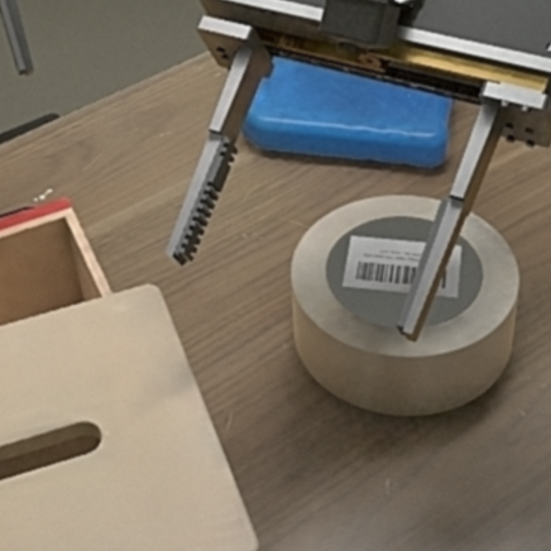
<question>What distance separates the point at 353,379 from the camera?</question>
<answer>63.3 centimeters</answer>
<question>What distance separates the point at 5,409 from the camera?</question>
<answer>51.7 centimeters</answer>
<question>What distance separates the point at 533,143 from the camera?</question>
<answer>49.1 centimeters</answer>
<question>What distance separates the point at 14,337 from the camera?</question>
<answer>54.4 centimeters</answer>
